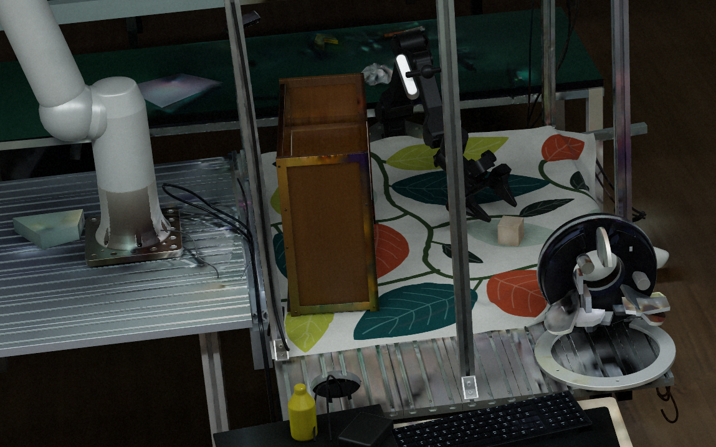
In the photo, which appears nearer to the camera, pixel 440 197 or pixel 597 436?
pixel 597 436

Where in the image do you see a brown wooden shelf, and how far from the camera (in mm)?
(316, 132), 4321 mm

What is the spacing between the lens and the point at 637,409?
5027 mm

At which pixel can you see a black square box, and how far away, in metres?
(366, 431), 3.671 metres

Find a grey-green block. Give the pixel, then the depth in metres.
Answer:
(50, 225), 4.373 metres

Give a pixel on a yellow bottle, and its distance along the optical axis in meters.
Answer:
(305, 403), 3.659 meters

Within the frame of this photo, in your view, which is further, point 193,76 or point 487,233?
point 193,76

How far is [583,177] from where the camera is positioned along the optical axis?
4705 millimetres

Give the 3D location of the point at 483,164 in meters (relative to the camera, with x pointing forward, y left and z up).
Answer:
(4.317, -0.285, 0.134)

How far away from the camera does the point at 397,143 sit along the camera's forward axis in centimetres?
475.6

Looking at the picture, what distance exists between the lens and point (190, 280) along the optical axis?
4178mm

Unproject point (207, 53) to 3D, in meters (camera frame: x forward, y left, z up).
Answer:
(5.520, 0.437, 0.496)

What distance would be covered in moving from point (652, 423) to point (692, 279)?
75.7 cm

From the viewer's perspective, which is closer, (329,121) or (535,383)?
(535,383)

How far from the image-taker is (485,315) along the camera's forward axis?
407.9 centimetres

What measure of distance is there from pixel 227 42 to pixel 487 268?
1613 mm

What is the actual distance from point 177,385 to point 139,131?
50.39 inches

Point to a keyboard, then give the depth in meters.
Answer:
(563, 408), 3.747 meters

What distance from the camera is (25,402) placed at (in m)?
5.257

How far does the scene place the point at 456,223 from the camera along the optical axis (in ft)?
11.968

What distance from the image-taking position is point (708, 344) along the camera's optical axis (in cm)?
528.5

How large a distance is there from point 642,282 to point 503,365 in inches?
13.12
